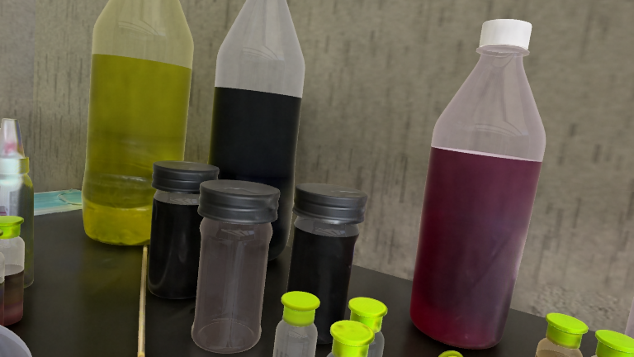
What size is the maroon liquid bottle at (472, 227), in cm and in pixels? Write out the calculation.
Physical span ≈ 19.1 cm
Endpoints: (450, 345), (507, 44)
Span in the image = √((507 − 450)² + (345 − 44)²) = 306 px
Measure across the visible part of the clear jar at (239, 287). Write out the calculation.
Physical span ≈ 3.7 cm
Endpoints: (197, 284), (264, 289)
Span in the image = √((264 − 197)² + (289 − 284)²) = 67 px
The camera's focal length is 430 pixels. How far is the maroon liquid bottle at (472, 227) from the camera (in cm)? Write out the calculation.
Depth = focal length × physical span / span in the image = 430 × 19.1 / 306 = 26.8 cm
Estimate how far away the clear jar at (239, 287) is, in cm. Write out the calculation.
Depth = focal length × physical span / span in the image = 430 × 3.7 / 67 = 23.7 cm
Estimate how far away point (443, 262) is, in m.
0.273
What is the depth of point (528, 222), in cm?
27.3
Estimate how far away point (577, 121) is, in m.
0.333
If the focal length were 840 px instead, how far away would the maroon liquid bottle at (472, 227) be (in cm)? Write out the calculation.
Depth = focal length × physical span / span in the image = 840 × 19.1 / 306 = 52.4 cm
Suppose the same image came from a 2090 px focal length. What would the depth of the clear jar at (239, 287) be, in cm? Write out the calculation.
Depth = focal length × physical span / span in the image = 2090 × 3.7 / 67 = 115.4 cm
